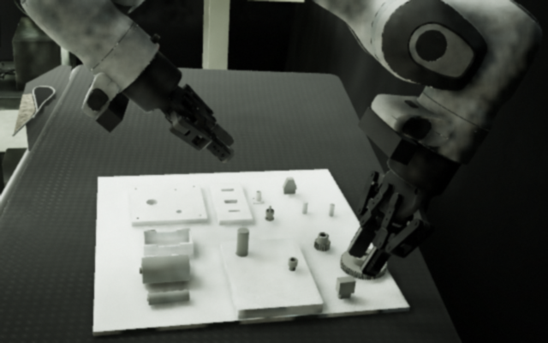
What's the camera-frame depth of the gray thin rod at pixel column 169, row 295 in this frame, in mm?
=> 853 millimetres.
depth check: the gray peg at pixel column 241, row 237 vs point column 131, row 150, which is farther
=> Point column 131, row 150.
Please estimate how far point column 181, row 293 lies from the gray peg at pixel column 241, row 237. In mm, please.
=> 115 millimetres.
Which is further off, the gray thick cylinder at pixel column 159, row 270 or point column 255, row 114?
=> Point column 255, row 114.
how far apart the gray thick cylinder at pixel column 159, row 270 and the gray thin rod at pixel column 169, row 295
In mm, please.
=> 39 millimetres.
